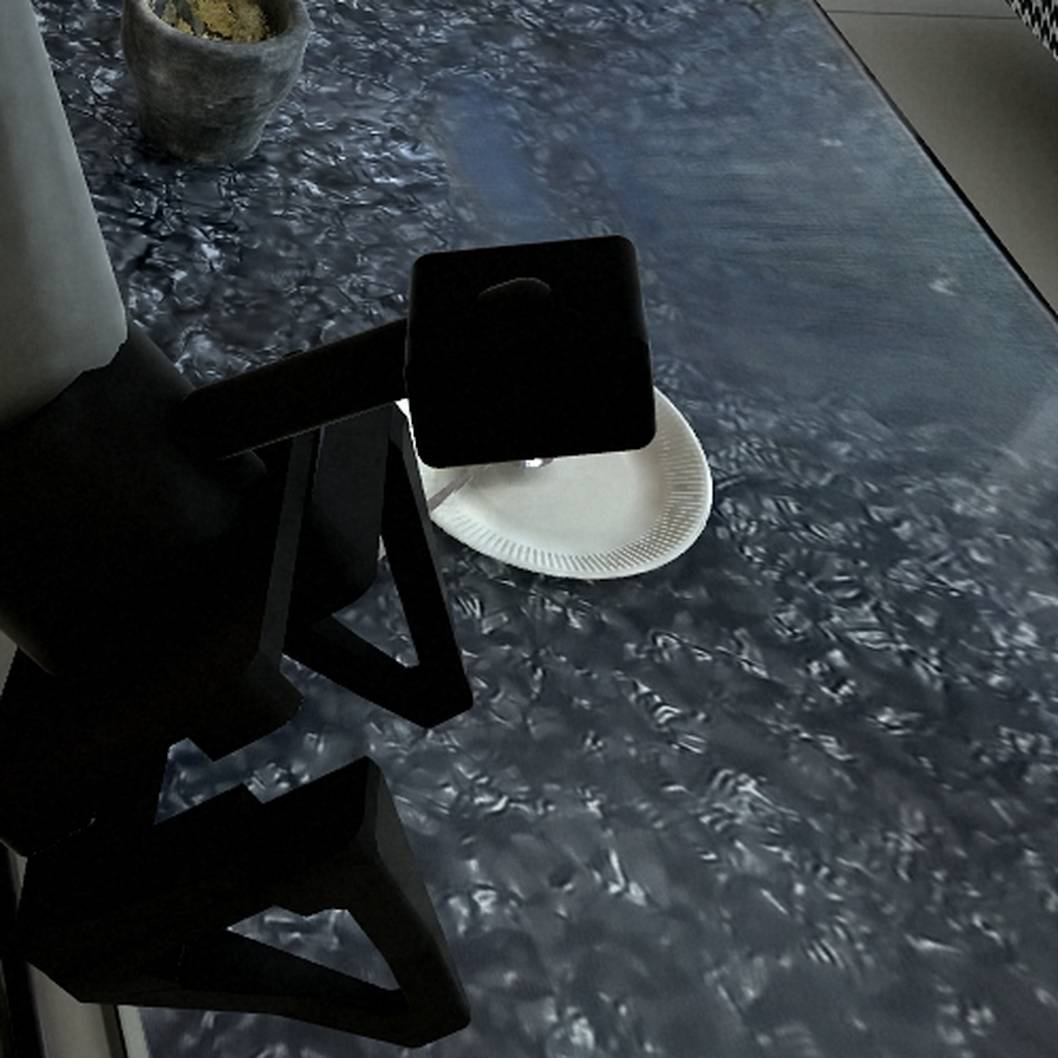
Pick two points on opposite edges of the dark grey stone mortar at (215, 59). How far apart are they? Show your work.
True size: about 10.4 cm
Edge pixels: (122, 59), (303, 59)
Size in pixels = 303 - 122 = 181 px
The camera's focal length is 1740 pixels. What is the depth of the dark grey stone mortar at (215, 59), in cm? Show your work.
Distance from the camera = focal length * true size / size in pixels = 1740 * 10.4 / 181 = 100.0 cm
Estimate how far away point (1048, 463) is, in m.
1.076
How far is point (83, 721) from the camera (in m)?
0.303
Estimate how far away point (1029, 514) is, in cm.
103.7
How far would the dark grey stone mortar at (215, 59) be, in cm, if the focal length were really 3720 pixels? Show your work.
Distance from the camera = focal length * true size / size in pixels = 3720 * 10.4 / 181 = 213.7 cm
